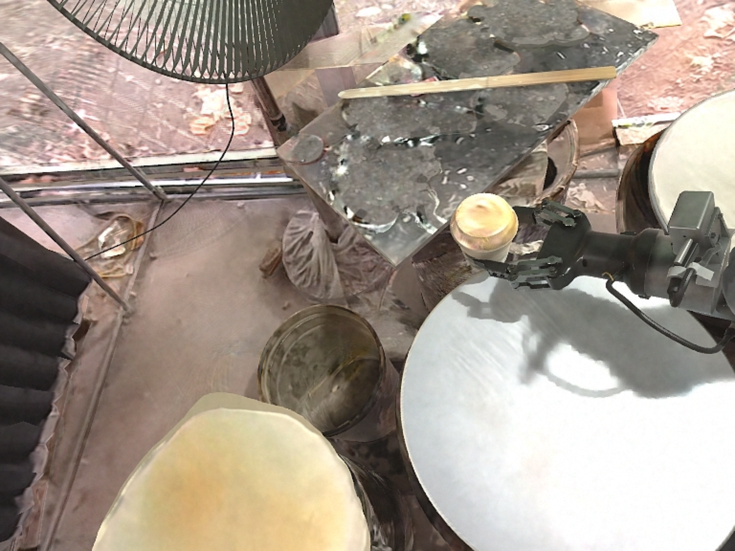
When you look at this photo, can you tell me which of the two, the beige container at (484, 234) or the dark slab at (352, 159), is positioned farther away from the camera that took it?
The dark slab is farther.
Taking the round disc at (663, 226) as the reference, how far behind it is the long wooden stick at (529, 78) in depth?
Looks like 142 mm.
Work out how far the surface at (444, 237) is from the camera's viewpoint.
It's roughly 899 mm from the lens.
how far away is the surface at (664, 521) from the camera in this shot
The surface at (664, 521) sits about 491 mm away.
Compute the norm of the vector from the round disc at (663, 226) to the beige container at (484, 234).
I get 308 mm.
